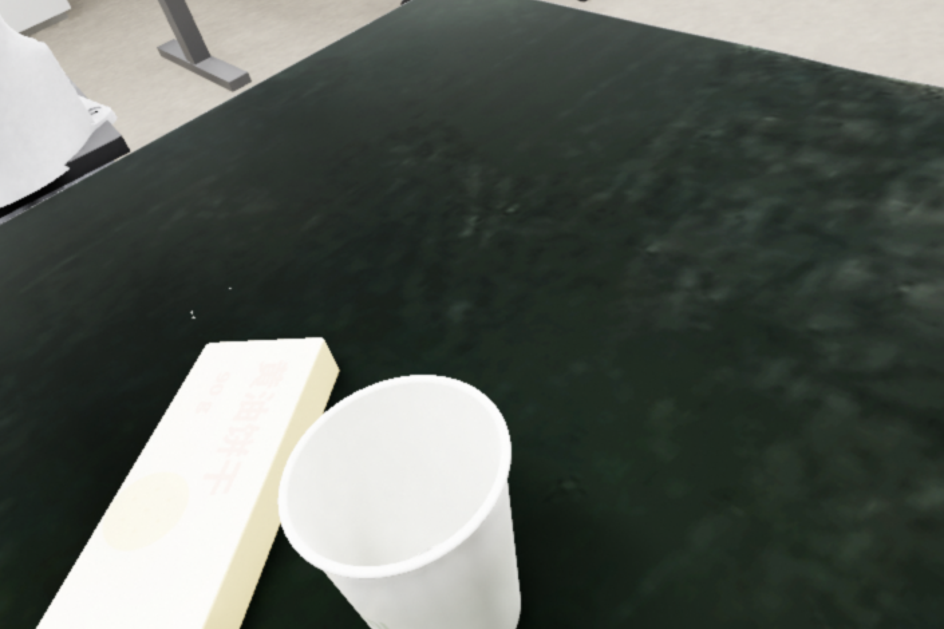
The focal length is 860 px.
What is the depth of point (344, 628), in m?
0.320
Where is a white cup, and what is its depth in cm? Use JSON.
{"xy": [437, 493], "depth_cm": 31.8}
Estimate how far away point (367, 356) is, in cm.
43.5
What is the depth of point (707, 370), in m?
0.374
